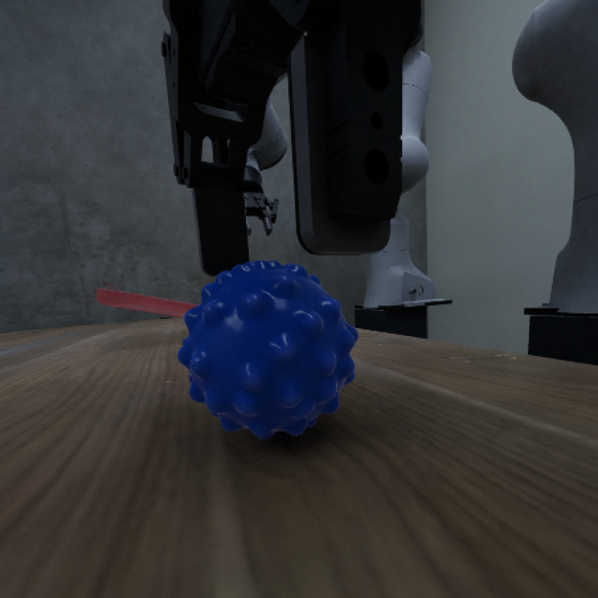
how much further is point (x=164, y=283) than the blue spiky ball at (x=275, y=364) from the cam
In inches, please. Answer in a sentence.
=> The range offset of point (x=164, y=283) beyond the blue spiky ball at (x=275, y=364) is 42.1 inches.
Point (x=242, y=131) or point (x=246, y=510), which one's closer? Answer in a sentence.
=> Weighing point (x=246, y=510) against point (x=242, y=131) for camera distance, the nearer is point (x=246, y=510).
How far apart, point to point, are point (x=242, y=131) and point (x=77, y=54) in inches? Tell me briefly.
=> Straight-line distance, point (x=242, y=131) to point (x=77, y=54): 52.7 inches.
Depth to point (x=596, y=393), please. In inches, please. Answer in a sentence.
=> Relative to the camera, point (x=596, y=393) sits at a depth of 4.7 inches.
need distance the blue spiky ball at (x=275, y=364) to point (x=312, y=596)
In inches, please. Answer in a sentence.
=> The distance of the blue spiky ball at (x=275, y=364) from point (x=312, y=596) is about 2.0 inches.
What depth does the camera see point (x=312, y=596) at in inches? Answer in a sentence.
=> Point (x=312, y=596) is at a depth of 1.7 inches.
